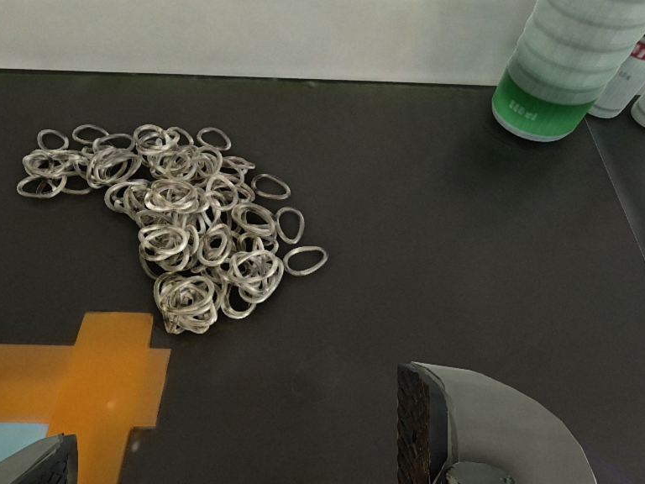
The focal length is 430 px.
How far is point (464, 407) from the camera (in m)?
0.062
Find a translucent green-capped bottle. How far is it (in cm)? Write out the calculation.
Location: (570, 72)
Edge pixels: (526, 21), (609, 81)
Apparent span = √((609 − 526)² + (81 − 21)²) = 102 px
Physical span ≈ 6.7 cm
Distance = focal length × physical span ÷ apparent span = 430 × 6.7 ÷ 102 = 28.2 cm
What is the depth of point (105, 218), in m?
0.297
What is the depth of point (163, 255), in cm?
24.9
